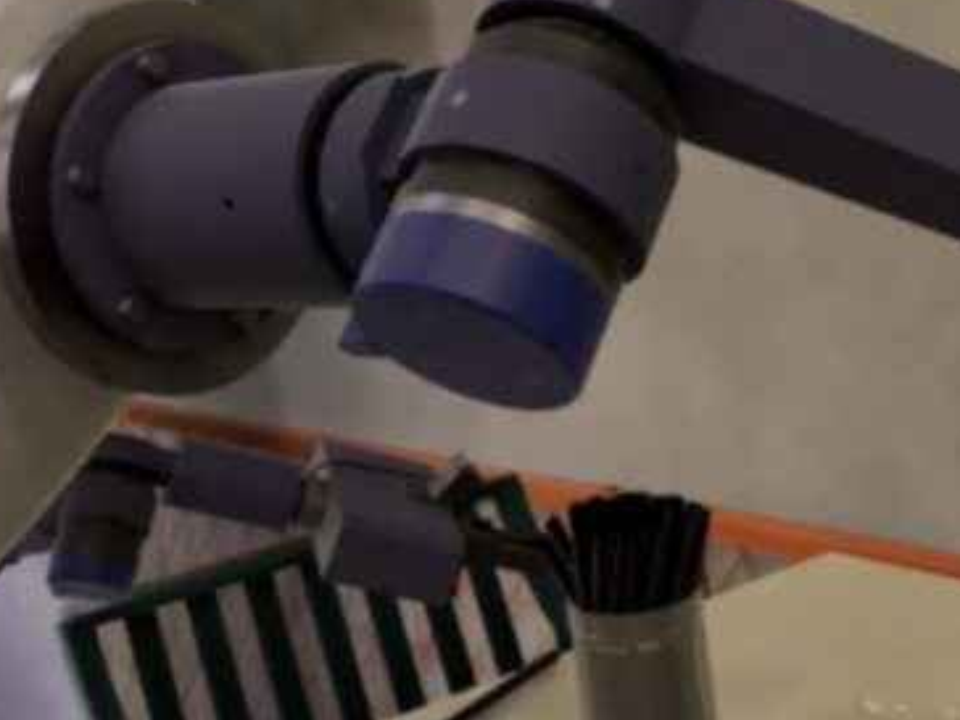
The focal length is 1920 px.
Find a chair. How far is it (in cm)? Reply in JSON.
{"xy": [90, 679], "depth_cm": 172.7}
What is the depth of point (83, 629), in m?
1.742
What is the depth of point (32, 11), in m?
0.818
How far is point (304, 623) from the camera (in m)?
2.851
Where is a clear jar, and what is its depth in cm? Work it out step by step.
Position in the image: (658, 660)
Edges: (577, 689), (711, 673)
Apparent span = sqrt((711 - 577)^2 + (689 - 673)^2) = 135 px
Actual span: about 9.3 cm
Distance from the camera = focal length * actual span / apparent span = 1920 * 9.3 / 135 = 132.3 cm
